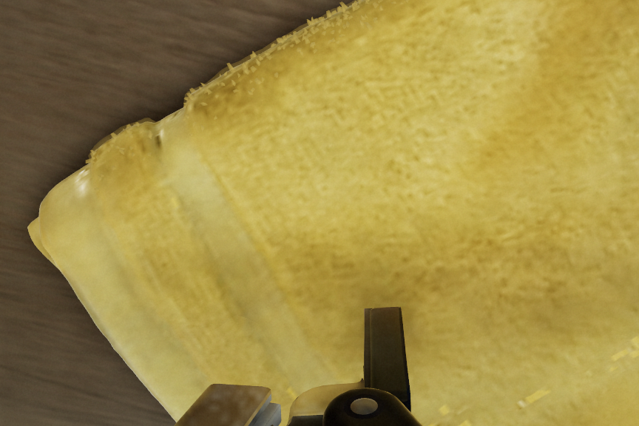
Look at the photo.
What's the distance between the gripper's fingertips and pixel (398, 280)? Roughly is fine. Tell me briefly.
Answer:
Looks like 4 cm.
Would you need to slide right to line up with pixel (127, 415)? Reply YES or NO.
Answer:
NO
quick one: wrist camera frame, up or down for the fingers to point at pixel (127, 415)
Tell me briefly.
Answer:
Head down to aim at pixel (127, 415).
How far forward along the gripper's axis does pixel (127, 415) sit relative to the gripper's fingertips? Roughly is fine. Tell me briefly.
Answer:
Roughly 5 cm.
